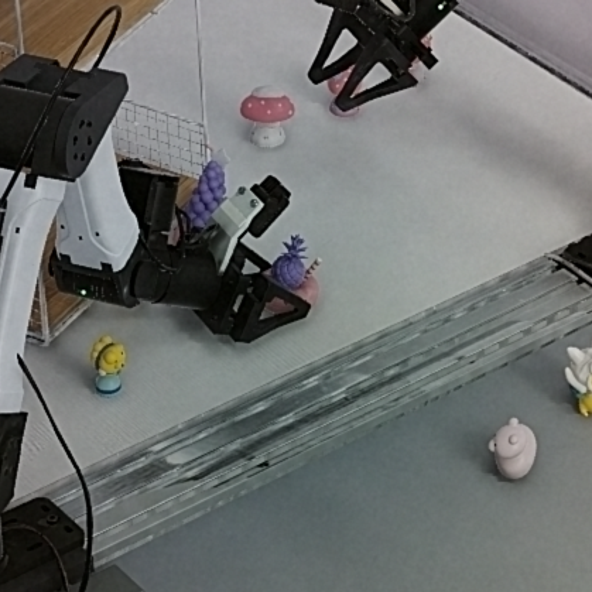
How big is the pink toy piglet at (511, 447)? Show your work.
Real size ≈ 4.4 cm
Opposite edges: (496, 432), (531, 466)
Size in pixels = sqrt((531 - 496)^2 + (466 - 432)^2) = 49 px
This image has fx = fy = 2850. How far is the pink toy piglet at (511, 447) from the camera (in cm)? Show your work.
Distance = focal length * real size / size in pixels = 2850 * 4.4 / 49 = 255.9 cm
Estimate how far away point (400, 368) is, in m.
2.632
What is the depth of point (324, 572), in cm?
241.4
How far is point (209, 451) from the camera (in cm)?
252.1
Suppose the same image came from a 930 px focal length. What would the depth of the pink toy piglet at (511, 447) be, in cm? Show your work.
Distance = focal length * real size / size in pixels = 930 * 4.4 / 49 = 83.5 cm
